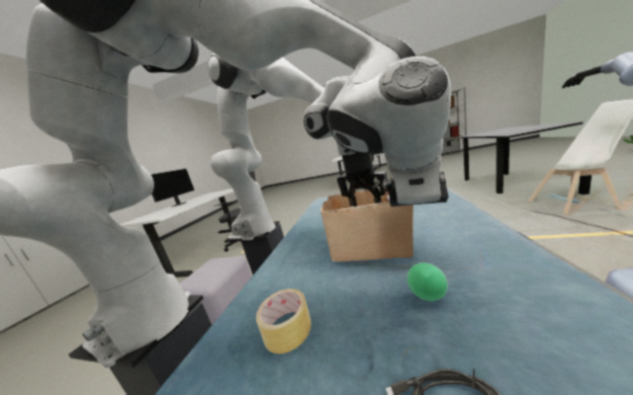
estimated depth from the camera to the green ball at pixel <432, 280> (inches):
13.1
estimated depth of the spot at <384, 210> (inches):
18.2
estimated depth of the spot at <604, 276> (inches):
44.2
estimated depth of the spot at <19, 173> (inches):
11.1
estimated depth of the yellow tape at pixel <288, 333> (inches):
12.5
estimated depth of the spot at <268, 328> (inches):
12.4
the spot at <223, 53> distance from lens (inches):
11.7
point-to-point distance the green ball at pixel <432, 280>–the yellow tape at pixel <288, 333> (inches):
10.3
